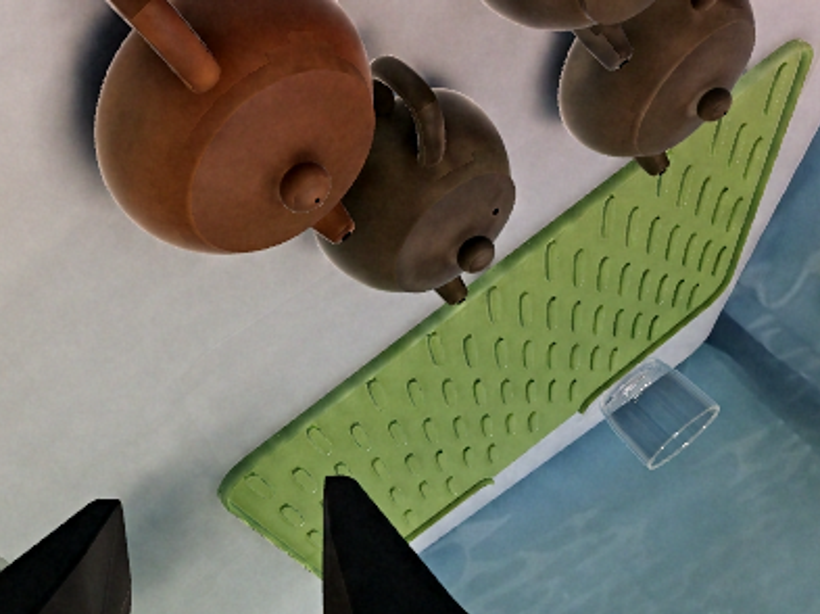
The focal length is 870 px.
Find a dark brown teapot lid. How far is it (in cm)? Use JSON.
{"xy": [706, 78], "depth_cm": 32.5}
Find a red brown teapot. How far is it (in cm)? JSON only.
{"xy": [186, 88], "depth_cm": 20.6}
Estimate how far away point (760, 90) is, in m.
0.479
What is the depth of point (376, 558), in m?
0.067
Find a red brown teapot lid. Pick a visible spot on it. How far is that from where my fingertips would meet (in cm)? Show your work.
Where the fingertips would meet: pixel (224, 534), depth ~ 9.5 cm
Red brown teapot lid: pixel (245, 195), depth ~ 22.5 cm
Ahead = object depth - fingertip depth = 22.5 - 9.5 = 13.0 cm
Right of the fingertips ~ -0.5 cm
Down from the fingertips ~ -5.7 cm
Straight-line distance = sqrt(ahead**2 + right**2 + down**2) = sqrt(13.0**2 + (-0.5)**2 + (-5.7)**2) = 14.2 cm
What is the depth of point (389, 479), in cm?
58.1
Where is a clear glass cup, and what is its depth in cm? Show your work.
Location: (658, 397)
Edges: (624, 441), (687, 378)
Span in the image = sqrt((687 - 624)**2 + (441 - 378)**2) = 89 px
True span ~ 7.2 cm
Depth = focal length * true span / span in the image = 870 * 7.2 / 89 = 70.4 cm
